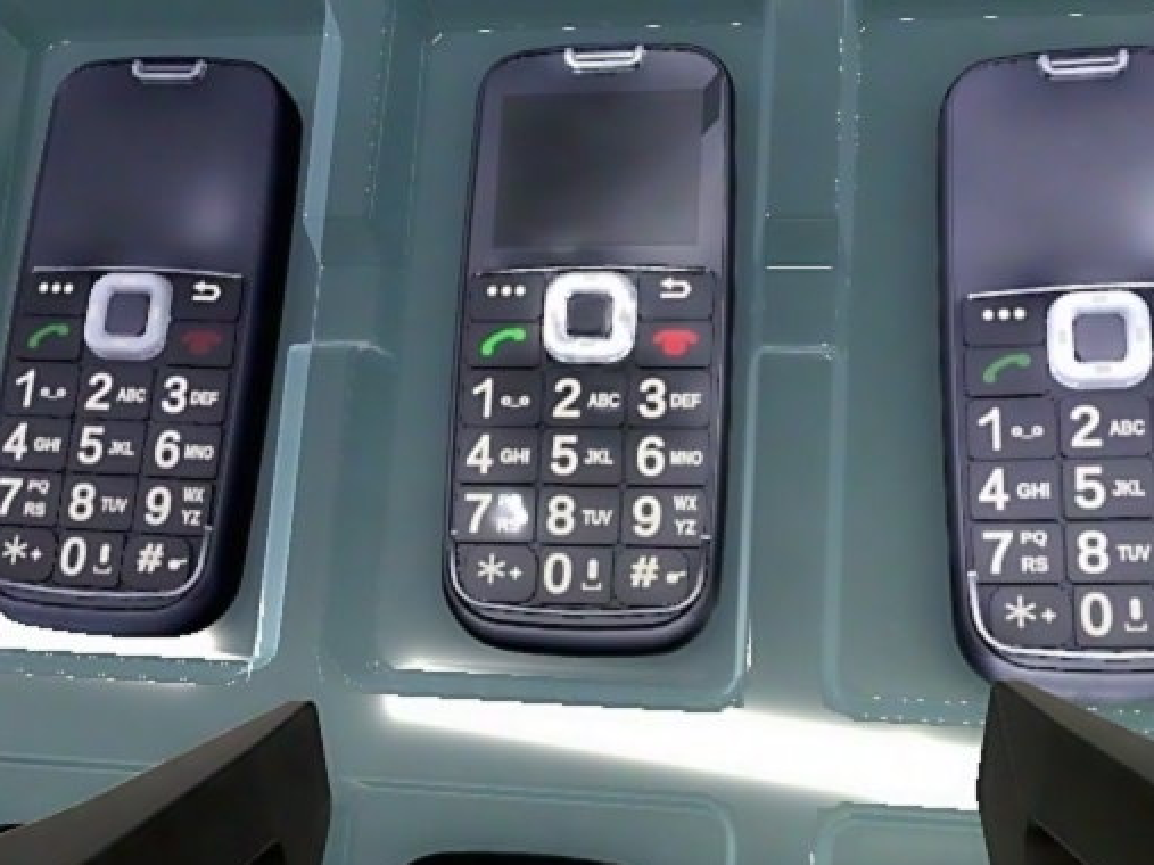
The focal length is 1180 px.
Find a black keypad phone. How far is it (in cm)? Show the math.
Pixel: (549, 410)
Edges: (577, 657), (610, 43)
Span in pixels = √((610 - 577)² + (657 - 43)²) = 615 px
Actual span ≈ 12.0 cm
Depth = focal length × actual span / span in pixels = 1180 × 12.0 / 615 = 23.0 cm
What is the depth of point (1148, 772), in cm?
8.2
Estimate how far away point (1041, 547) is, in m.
0.204
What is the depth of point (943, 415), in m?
0.215
